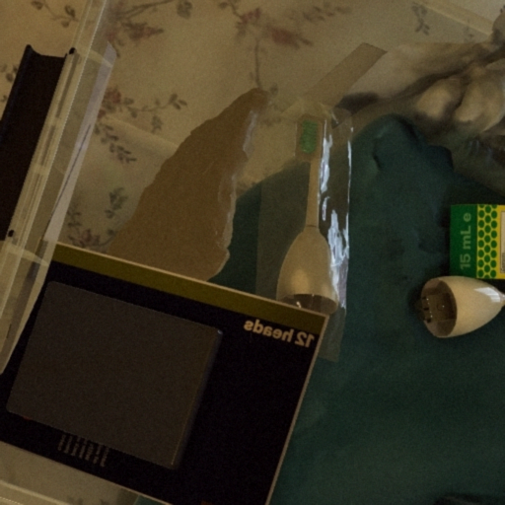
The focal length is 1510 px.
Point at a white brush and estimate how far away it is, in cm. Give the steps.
Location: (295, 175)
Opposite edges: (258, 224), (348, 228)
Size in the image = sqrt((348 - 258)**2 + (228 - 224)**2) = 90 px
Actual size ~ 5.6 cm
Depth = focal length * actual size / size in the image = 1510 * 5.6 / 90 = 94.0 cm
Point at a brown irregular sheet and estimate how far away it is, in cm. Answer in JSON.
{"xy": [175, 208], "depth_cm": 96.6}
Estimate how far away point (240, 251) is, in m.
1.021
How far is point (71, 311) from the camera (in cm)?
90.9
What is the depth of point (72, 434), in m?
0.897
